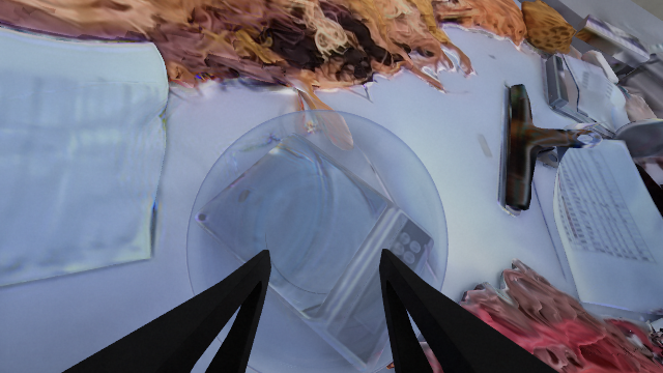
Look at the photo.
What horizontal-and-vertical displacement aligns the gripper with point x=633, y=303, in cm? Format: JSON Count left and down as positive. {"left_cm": -39.2, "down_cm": 17.4}
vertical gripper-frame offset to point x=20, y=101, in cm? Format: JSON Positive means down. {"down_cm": -6.5}
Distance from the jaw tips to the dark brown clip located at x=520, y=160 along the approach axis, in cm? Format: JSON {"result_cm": 24.5}
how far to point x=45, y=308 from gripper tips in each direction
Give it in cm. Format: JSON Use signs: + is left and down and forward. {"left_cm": 24.5, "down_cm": 9.3, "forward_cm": 3.2}
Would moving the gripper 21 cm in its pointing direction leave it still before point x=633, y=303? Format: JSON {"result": false}
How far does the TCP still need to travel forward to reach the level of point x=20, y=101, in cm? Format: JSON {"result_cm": 17.3}
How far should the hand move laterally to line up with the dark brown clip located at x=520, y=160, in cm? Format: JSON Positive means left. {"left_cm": -29.7}
